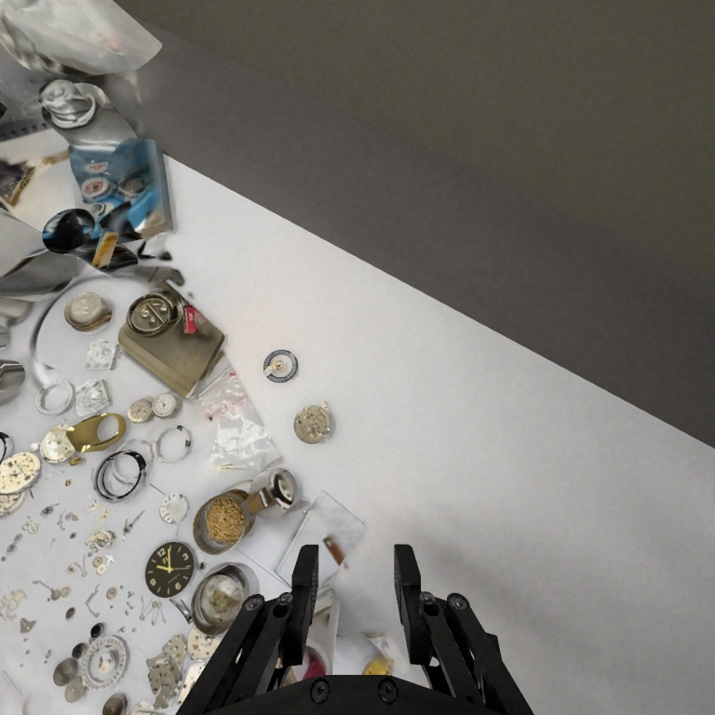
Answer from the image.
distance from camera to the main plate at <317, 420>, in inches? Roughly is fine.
Somewhere near 7 in.
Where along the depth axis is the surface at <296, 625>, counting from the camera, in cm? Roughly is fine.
Roughly 8 cm.
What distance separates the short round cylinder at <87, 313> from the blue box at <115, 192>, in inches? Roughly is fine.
That's roughly 4 in.
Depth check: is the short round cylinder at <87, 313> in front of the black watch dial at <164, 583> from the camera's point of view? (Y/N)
N.
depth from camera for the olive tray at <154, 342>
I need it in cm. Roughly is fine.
Depth: 19 cm.
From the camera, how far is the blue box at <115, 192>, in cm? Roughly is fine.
About 22 cm.
